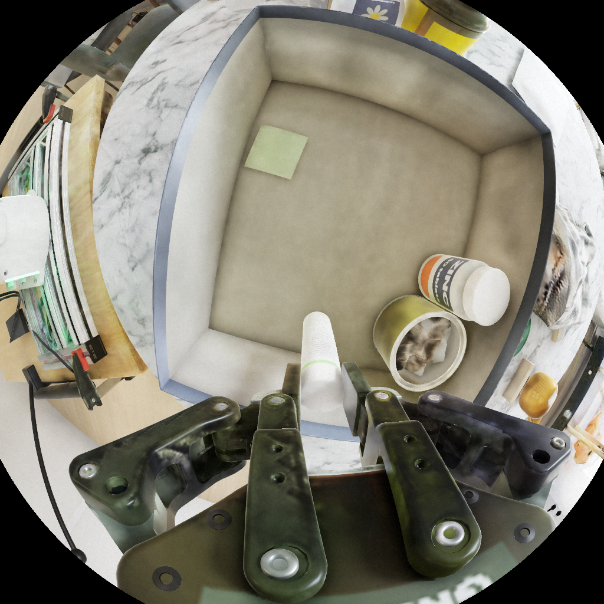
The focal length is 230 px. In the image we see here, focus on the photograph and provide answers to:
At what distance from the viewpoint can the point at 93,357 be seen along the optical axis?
0.880 ft

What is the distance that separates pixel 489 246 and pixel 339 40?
23.8cm

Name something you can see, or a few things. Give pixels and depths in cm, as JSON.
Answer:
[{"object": "sticky note", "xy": [281, 158], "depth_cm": 20.2}, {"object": "open round container", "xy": [404, 342], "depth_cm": 21.1}]

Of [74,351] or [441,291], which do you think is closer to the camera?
[441,291]

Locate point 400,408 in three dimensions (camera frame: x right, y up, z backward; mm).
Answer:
(31, -34, -65)

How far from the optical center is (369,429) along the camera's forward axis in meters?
0.06

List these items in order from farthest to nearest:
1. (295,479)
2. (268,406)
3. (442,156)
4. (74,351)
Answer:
(74,351) → (442,156) → (268,406) → (295,479)

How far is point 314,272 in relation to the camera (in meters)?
0.23

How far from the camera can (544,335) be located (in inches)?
10.01

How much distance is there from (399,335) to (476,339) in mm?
87

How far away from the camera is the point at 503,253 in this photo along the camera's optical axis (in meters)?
0.16

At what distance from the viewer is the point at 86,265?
10.42 inches

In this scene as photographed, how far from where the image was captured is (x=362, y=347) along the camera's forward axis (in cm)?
25.6

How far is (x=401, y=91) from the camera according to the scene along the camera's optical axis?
0.15 meters

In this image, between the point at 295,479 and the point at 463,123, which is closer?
the point at 295,479

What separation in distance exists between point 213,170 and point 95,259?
10.90 inches

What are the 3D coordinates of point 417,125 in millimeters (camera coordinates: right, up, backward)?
(129, 197, -186)

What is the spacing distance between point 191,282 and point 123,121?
275 millimetres
